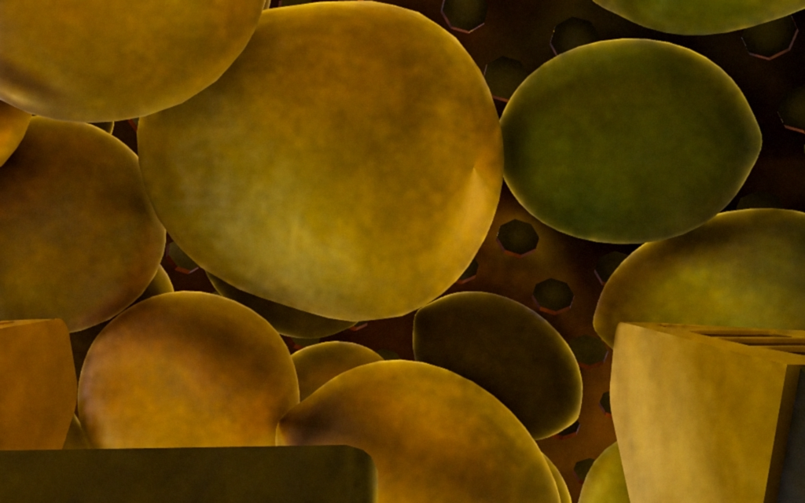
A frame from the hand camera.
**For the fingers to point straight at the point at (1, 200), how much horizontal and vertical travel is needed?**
left 6.8 cm and up 1.6 cm

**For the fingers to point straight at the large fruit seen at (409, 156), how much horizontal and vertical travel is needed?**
right 1.1 cm and up 2.8 cm

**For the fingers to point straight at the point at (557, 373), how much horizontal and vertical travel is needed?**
right 4.8 cm and down 3.7 cm

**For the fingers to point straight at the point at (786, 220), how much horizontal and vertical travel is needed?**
right 9.2 cm and up 0.7 cm

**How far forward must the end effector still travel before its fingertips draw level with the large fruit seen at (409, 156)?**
2.7 cm

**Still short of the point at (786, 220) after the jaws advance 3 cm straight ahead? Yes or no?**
yes

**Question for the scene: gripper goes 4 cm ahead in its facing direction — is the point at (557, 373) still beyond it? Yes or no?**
yes

